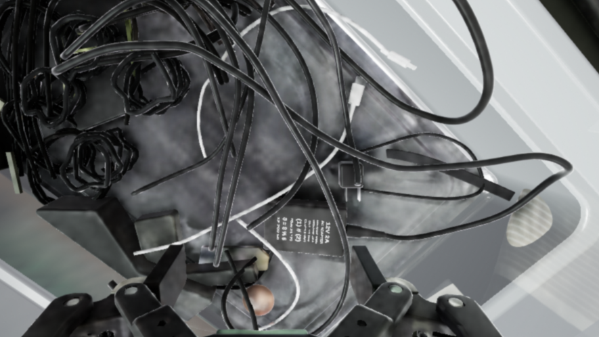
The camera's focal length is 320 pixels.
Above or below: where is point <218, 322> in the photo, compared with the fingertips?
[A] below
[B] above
A
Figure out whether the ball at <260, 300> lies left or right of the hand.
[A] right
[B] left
B
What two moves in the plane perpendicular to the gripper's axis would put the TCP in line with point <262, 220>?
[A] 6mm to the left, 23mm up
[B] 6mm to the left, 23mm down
B
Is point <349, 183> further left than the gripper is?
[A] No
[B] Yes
A
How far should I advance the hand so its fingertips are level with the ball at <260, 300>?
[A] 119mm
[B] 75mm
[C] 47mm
A
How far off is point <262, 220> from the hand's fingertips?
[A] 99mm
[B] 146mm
A
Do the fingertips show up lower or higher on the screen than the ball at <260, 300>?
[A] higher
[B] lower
A
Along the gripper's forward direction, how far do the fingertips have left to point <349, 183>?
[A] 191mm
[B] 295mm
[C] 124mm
C
